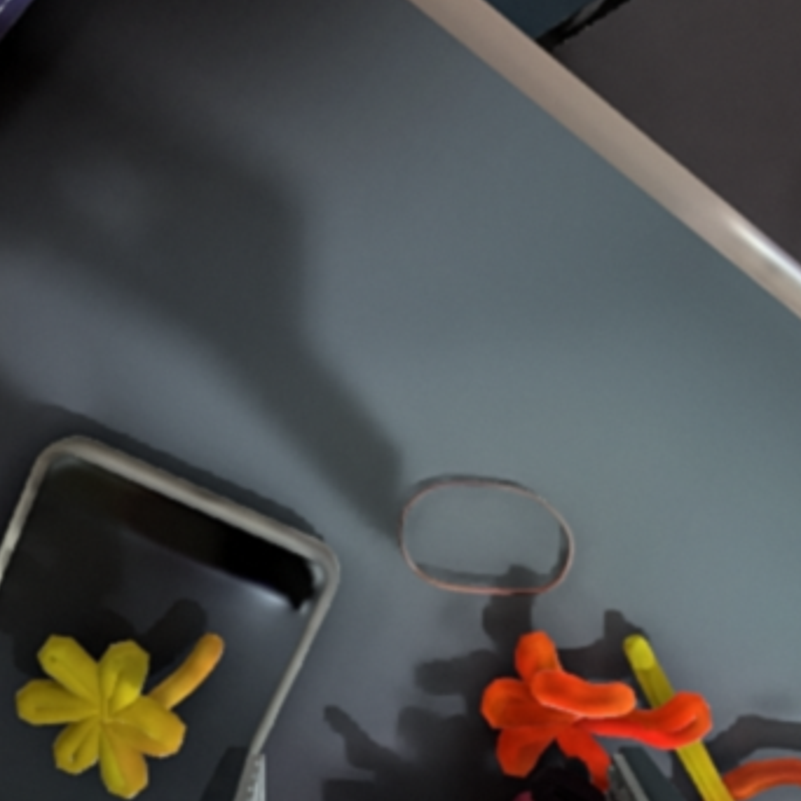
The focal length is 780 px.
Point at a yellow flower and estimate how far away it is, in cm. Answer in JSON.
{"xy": [151, 724], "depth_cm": 18.1}
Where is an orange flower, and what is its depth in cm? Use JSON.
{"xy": [607, 710], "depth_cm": 19.1}
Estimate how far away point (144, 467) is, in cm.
19.9
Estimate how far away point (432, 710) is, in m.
0.219
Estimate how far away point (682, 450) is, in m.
0.210
